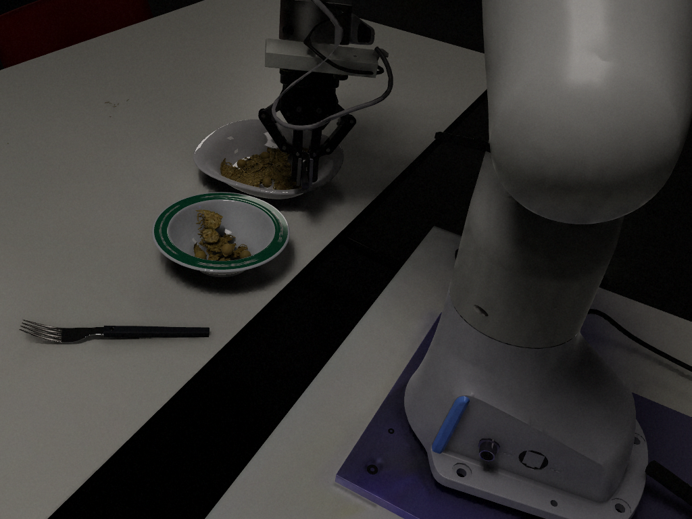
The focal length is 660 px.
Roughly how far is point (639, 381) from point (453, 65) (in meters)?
0.935

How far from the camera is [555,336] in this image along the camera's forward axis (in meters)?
0.497

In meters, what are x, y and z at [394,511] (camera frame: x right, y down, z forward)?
(0.042, 0.214, 0.562)

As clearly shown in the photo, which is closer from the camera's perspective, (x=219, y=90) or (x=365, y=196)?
(x=365, y=196)

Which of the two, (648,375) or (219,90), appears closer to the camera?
(648,375)

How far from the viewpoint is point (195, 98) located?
1.200 meters

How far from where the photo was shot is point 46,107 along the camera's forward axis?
3.653 ft

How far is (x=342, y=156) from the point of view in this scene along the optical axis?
3.296 ft

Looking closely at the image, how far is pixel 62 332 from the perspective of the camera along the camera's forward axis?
712 mm

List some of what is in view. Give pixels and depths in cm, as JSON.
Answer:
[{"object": "fork", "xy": [130, 331], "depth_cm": 71.3}]

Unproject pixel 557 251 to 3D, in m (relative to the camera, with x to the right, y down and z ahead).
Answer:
(0.146, -0.005, 0.456)

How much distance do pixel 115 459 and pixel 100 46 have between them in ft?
3.253

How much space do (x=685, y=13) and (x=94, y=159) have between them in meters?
0.863

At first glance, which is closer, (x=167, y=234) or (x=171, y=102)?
(x=167, y=234)

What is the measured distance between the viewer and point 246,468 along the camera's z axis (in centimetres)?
58.3

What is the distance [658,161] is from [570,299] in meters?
0.168

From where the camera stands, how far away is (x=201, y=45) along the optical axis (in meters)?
1.400

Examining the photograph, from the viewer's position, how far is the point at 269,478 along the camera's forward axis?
57.8 centimetres
